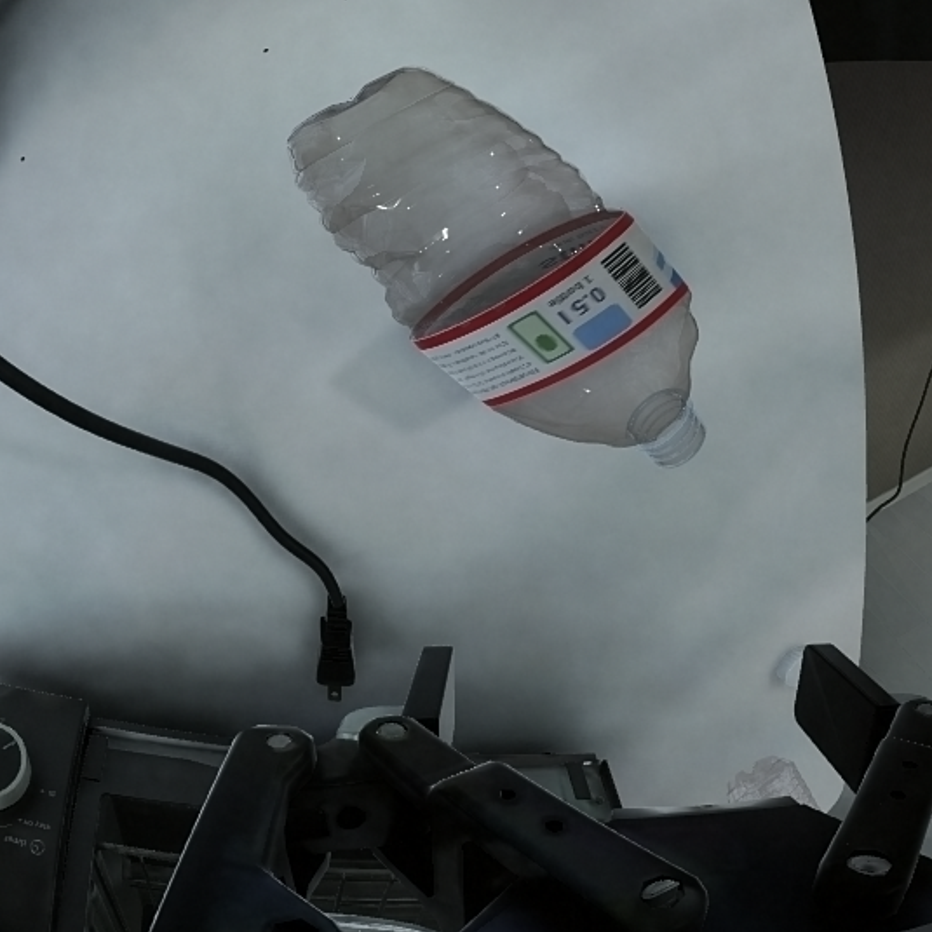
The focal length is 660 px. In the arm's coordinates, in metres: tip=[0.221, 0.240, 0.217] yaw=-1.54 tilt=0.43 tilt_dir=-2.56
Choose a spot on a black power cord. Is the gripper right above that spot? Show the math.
Black power cord: at (337, 624)
Going straight down, the gripper lands at: (512, 440)
Error right in the picture ≈ -0.081 m
Error up in the picture ≈ -0.076 m
Picture right, in the arm's axes = (cos(yaw), sin(yaw)) = (cos(-1.54), sin(-1.54)) = (0.031, -1.000)
Picture up, in the arm's axes = (-sin(yaw), cos(yaw)) = (1.000, 0.031)
Move = error right · picture right + error up · picture up = -0.081 · (0.031, -1.000) + (-0.076) · (1.000, 0.031) = (-0.079, 0.079) m
Goal = tip + move = (0.221, 0.240) + (-0.079, 0.079) = (0.142, 0.319) m
Length of the move = √((-0.079)² + 0.079²) = 0.112 m
Lined up (within 0.02 m)? 0.112 ≥ 0.02, so no
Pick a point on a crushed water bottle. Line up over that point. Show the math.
Crushed water bottle: at (593, 364)
Going straight down, the gripper lands at: (512, 440)
Error right in the picture ≈ 0.015 m
Error up in the picture ≈ 0.051 m
Picture right, in the arm's axes = (cos(yaw), sin(yaw)) = (cos(-1.54), sin(-1.54)) = (0.031, -1.000)
Picture up, in the arm's axes = (-sin(yaw), cos(yaw)) = (1.000, 0.031)
Move = error right · picture right + error up · picture up = 0.015 · (0.031, -1.000) + 0.051 · (1.000, 0.031) = (0.051, -0.013) m
Goal = tip + move = (0.221, 0.240) + (0.051, -0.013) = (0.272, 0.227) m
Length of the move = √(0.051² + (-0.013)²) = 0.053 m
Lined up already (within 0.02 m)? 0.053 ≥ 0.02, so no
